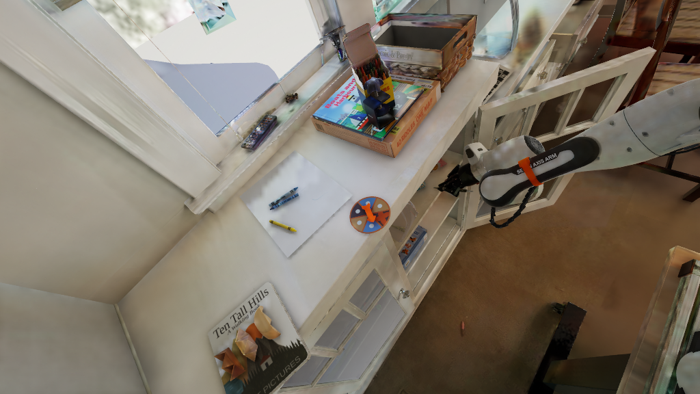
Query: What is the width of the white paper sheet located at (304, 206)?
Result: 21.5 cm, roughly.
Query: which one is more distant the basket located at (424, 44) or the black remote located at (251, 146)
Result: The basket is farther.
Query: Estimate how far from the lens the picture book located at (340, 102) is.
Result: Looks like 76.4 cm.
Query: Camera distance of the cardboard game box located at (430, 96)?
Result: It's roughly 69.1 cm from the lens.
